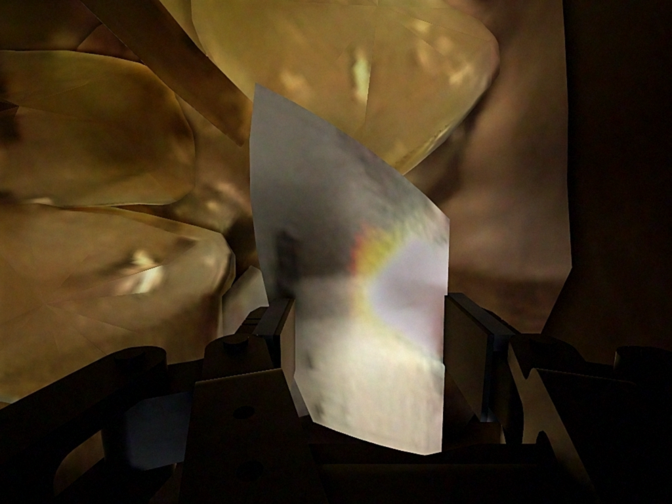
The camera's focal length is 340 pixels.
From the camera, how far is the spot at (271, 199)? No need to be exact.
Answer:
About 10 cm
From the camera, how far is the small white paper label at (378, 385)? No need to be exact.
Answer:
About 11 cm
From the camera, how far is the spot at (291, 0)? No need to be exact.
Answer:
About 15 cm
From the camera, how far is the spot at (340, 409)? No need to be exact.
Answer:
About 11 cm
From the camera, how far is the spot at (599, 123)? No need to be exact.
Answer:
About 17 cm
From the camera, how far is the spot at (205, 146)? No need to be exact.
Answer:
About 23 cm
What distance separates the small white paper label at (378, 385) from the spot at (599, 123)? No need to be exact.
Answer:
About 18 cm
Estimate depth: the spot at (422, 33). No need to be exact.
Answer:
About 16 cm
